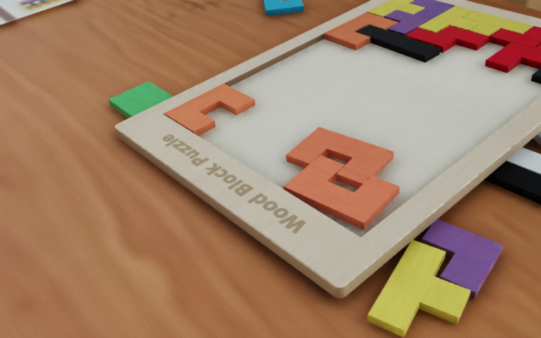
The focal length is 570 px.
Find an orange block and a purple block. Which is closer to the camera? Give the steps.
Orange block: at (309, 188), depth ≈ 26.6 cm
Purple block: at (468, 257), depth ≈ 23.4 cm
Compare the depths: 23.4 < 26.6
Closer: purple block
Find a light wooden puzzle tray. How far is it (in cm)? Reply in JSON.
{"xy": [303, 89], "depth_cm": 34.8}
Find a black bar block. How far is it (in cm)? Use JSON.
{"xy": [430, 52], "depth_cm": 36.1}
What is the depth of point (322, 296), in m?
0.23
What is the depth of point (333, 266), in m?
0.23
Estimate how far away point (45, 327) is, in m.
0.23
